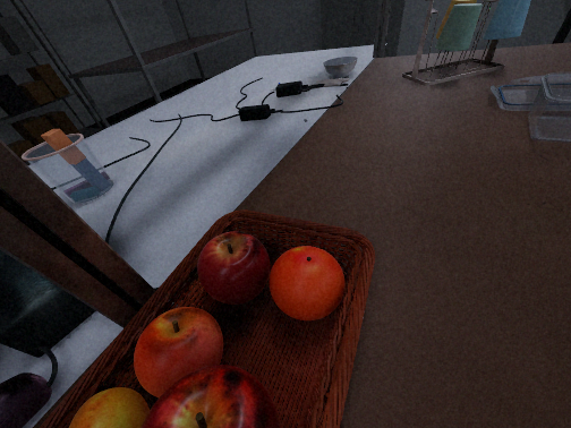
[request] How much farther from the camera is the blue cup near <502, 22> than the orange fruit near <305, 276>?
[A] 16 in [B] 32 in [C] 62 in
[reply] [A] 16 in
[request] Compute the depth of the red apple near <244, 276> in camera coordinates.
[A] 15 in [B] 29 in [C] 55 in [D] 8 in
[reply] [D] 8 in
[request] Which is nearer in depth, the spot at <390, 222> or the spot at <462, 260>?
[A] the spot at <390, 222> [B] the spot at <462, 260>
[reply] [B] the spot at <462, 260>
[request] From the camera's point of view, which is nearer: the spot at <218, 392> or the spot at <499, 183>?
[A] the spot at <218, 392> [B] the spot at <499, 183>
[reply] [A] the spot at <218, 392>
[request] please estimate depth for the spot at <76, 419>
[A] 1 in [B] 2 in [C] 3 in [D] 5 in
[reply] [D] 5 in
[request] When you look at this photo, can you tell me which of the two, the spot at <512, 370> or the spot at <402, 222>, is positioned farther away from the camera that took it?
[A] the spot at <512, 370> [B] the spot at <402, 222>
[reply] [B] the spot at <402, 222>
